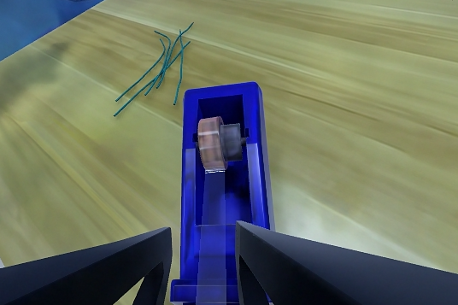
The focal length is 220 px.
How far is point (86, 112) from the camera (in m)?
0.275
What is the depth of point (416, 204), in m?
0.160
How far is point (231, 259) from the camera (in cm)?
11.4
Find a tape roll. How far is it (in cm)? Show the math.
Position in the image: (215, 145)
Opposite edges: (217, 117), (225, 169)
Size in pixels = √((225 - 217)² + (169 - 117)²) = 53 px
Actual size ≈ 3.3 cm
Distance from the camera = focal length · actual size / size in pixels = 220 · 3.3 / 53 = 13.7 cm
